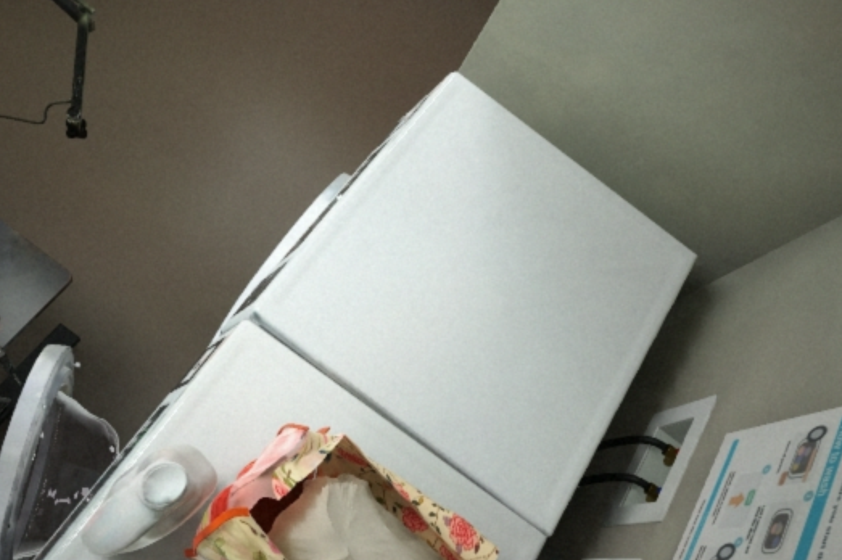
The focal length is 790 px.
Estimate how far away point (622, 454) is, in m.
1.693
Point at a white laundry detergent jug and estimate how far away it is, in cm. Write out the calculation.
Position in the image: (131, 527)
Endpoints: (122, 473), (169, 532)
Size in the image = √((169 - 122)² + (532 - 473)²) = 75 px
True size ≈ 9.8 cm
Depth = focal length · true size / size in the image = 790 · 9.8 / 75 = 103.2 cm
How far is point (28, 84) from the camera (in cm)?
256.0
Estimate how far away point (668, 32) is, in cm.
142.0
